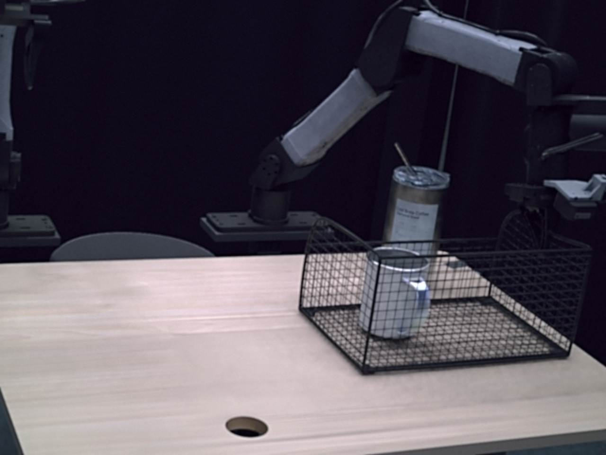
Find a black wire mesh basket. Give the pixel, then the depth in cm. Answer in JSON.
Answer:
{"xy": [476, 361], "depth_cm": 153.2}

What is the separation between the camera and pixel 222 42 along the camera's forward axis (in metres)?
3.244

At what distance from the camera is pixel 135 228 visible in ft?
10.913

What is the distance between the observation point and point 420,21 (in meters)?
1.661

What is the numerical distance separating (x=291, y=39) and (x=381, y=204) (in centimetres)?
56.3

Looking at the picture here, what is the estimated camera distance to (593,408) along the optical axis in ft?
4.772

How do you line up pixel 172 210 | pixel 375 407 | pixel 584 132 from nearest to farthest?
pixel 375 407
pixel 584 132
pixel 172 210

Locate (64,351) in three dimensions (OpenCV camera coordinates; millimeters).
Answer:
(-294, 153, 1424)

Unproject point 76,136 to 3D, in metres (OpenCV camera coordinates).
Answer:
(-0.615, -0.247, 3.145)

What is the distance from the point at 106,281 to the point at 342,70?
1.861m

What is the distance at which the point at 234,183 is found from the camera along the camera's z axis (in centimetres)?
339.2

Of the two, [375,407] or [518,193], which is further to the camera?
[518,193]

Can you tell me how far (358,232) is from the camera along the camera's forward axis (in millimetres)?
3604

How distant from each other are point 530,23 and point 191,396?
2.031m

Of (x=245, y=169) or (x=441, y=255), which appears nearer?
(x=441, y=255)

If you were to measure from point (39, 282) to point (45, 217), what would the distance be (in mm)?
208

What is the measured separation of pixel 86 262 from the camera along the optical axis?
1715 millimetres

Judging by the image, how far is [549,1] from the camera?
118.39 inches
